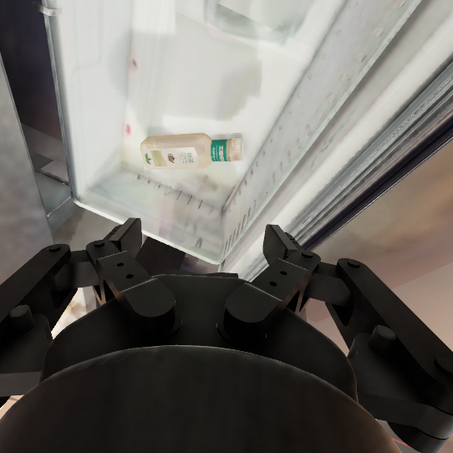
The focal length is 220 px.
1. Would you mind estimating how wide the drink bottle located at (199, 154) is?
A: 11.4 centimetres B: 6.8 centimetres C: 4.0 centimetres
B: 6.8 centimetres
2. Measure longest side of the drink bottle located at (199, 154).
A: 4.1 centimetres B: 6.7 centimetres C: 17.4 centimetres D: 10.8 centimetres
C: 17.4 centimetres
3. How far back from the lens is the drink bottle located at (199, 154)?
A: 261.8 centimetres B: 140.1 centimetres C: 75.0 centimetres D: 40.1 centimetres
D: 40.1 centimetres
